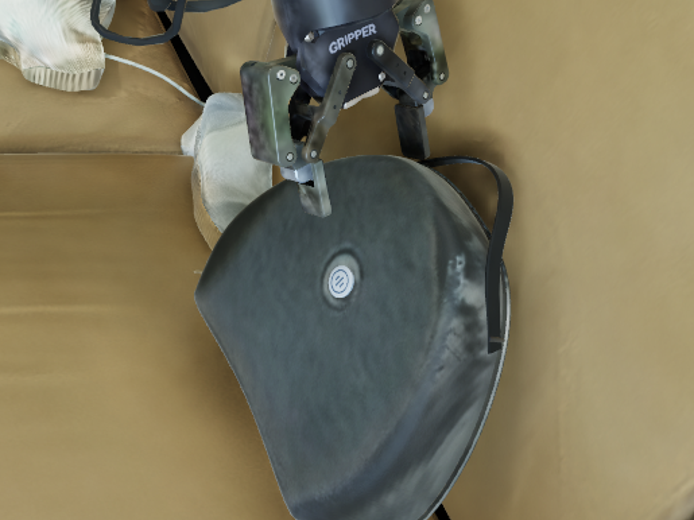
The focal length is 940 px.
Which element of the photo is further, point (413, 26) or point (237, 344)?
point (237, 344)

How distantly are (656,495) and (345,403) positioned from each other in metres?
0.193

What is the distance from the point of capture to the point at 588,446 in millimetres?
576

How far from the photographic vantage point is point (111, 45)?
1047 mm

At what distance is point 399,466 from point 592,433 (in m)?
0.120

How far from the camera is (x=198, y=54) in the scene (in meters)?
1.070

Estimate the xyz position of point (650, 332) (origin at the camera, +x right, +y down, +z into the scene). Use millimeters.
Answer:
(176, 42, 542)

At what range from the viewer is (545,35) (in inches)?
23.96

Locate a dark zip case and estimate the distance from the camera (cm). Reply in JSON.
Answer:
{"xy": [341, 303], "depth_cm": 60.6}

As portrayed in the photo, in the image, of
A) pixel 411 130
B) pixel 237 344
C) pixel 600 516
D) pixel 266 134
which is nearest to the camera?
pixel 266 134

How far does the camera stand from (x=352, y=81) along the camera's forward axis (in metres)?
0.567

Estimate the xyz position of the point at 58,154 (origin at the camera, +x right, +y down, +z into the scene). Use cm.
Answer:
(-27.6, -10.1, 89.8)

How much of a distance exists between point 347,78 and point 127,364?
29.3cm

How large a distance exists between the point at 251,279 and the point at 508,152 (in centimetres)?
20.0

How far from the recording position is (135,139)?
3.141 feet

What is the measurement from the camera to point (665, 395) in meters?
0.535

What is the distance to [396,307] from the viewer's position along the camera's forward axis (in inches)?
22.78

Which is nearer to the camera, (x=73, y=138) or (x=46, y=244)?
(x=46, y=244)
